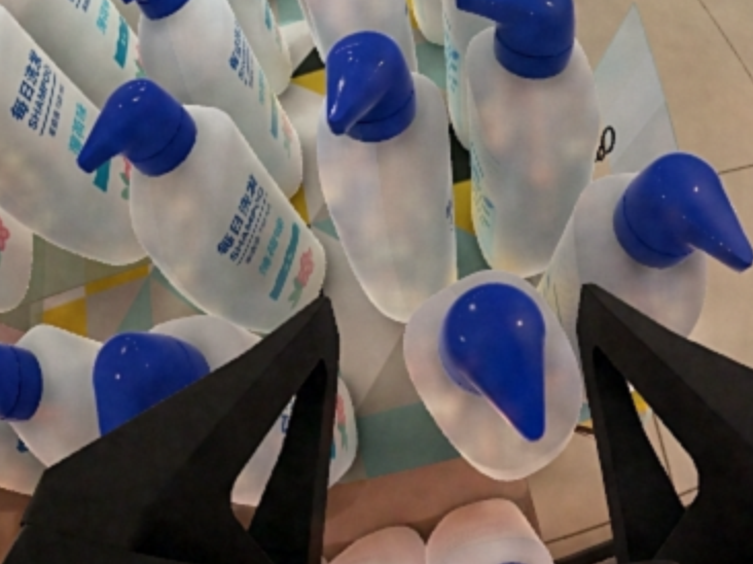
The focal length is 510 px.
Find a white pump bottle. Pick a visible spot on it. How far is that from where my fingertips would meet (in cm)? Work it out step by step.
Where the fingertips would meet: pixel (456, 312), depth ≈ 11.6 cm
White pump bottle: pixel (367, 73), depth ≈ 17.2 cm
Forward = object depth - fingertip depth = 17.2 - 11.6 = 5.6 cm
Right of the fingertips ≈ -3.0 cm
Down from the fingertips ≈ -8.0 cm
Total distance = √(forward² + right² + down²) = √(5.6² + (-3.0)² + (-8.0)²) = 10.2 cm
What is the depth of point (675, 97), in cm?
107.6
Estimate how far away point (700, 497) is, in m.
0.056
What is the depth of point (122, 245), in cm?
29.1
